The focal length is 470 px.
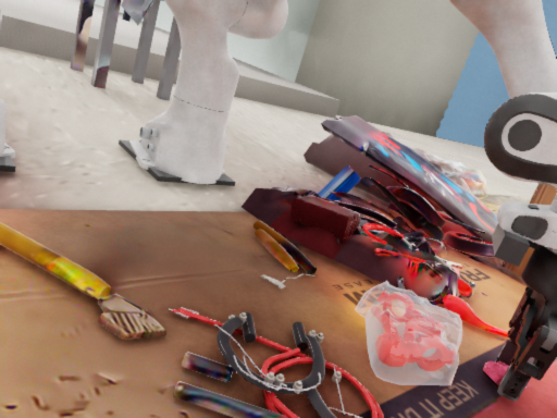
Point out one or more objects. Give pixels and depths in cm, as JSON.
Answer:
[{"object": "brake caliper", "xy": [321, 407], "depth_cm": 40.9}, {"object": "grey stool", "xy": [134, 10], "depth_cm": 130.7}, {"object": "red brake cables", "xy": [292, 361], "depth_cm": 46.2}]

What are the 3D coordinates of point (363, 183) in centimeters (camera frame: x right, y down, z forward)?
(18.0, -5.4, 99.6)

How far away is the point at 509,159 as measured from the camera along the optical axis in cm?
49.3

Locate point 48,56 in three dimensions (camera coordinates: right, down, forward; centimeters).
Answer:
(-86.3, -57.3, 176.8)

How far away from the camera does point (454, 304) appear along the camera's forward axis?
0.686 m

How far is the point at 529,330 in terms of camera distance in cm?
51.1

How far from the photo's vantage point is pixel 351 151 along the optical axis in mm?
1276

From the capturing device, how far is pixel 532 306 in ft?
1.689

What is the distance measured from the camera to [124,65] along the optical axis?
76.70 inches

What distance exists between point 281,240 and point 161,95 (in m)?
1.101

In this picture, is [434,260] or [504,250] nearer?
[504,250]

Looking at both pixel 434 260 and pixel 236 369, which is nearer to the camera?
pixel 236 369

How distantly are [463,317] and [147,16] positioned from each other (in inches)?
61.52

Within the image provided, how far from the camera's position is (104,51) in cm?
147.3

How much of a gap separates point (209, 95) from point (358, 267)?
40.4 centimetres

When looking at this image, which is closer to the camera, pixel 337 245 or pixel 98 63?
pixel 337 245

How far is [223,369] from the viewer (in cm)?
41.4
